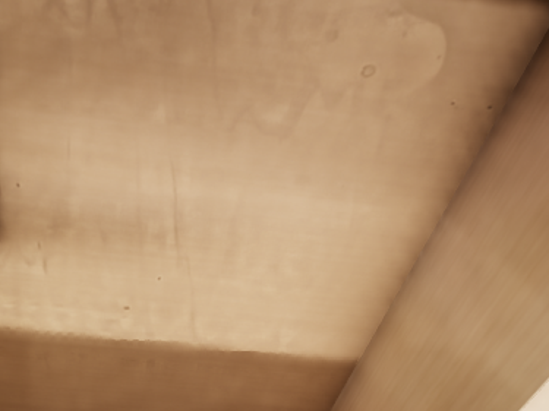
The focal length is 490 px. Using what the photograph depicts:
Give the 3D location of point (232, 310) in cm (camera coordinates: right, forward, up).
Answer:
(-2.6, 27.2, -5.9)

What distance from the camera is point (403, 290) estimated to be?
290 millimetres

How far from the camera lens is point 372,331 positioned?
0.304 m

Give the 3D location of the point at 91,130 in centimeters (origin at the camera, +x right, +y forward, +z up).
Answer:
(-8.0, 20.7, 3.3)

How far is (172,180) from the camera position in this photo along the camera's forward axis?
228 millimetres

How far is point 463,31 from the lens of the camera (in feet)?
0.779

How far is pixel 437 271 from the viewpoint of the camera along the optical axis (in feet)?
0.889

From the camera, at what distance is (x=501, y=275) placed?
237mm

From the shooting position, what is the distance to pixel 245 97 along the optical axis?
0.728 feet

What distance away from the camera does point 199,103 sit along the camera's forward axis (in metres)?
0.217

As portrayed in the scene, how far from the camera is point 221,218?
244 millimetres
